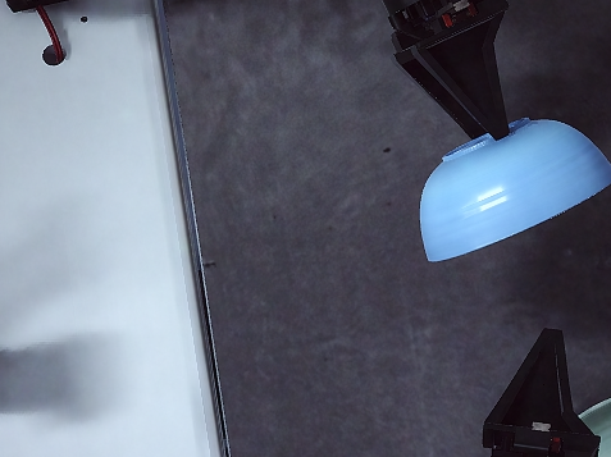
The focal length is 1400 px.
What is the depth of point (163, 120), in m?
1.09
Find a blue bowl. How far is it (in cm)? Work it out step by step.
Location: (466, 195)
Edge pixels: (420, 221), (591, 142)
Span in the image = √((591 − 420)² + (221 − 142)²) = 188 px
Actual span ≈ 12.0 cm
Depth = focal length × actual span ÷ span in the image = 1400 × 12.0 ÷ 188 = 89.4 cm
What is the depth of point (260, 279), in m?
1.05
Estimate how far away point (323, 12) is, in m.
1.11
